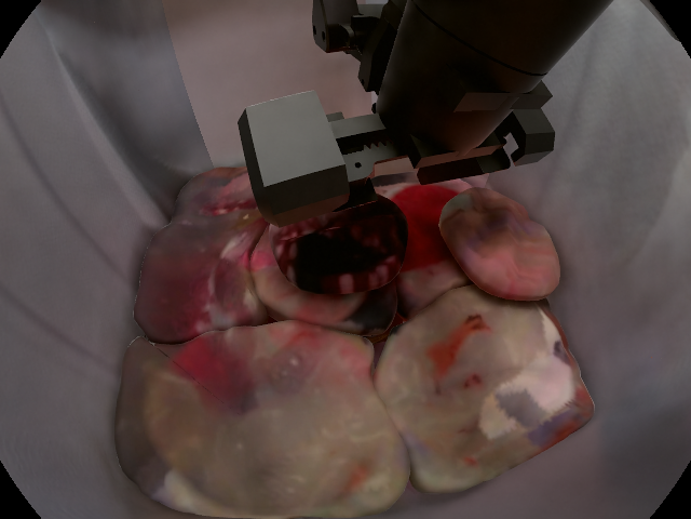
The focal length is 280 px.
The spot at pixel (340, 307) is at a depth of 8.0 inches.
The distance separating the pink cloth at pixel (505, 266) and the bunched cloth at pixel (475, 406) is roughly 3.9 inches.
From the spot at pixel (340, 307) to the spot at pixel (358, 44) it is 6.7 inches.
The distance from the camera to the bunched cloth at pixel (475, 406) is 5.9 inches.
Looking through the camera, the spot at pixel (358, 44) is about 4.1 inches away.
In this image, the depth of the pink cloth at pixel (505, 266) is roughly 6.9 inches.
From where the picture was taken, the spot at pixel (487, 320) is about 7.3 inches away.
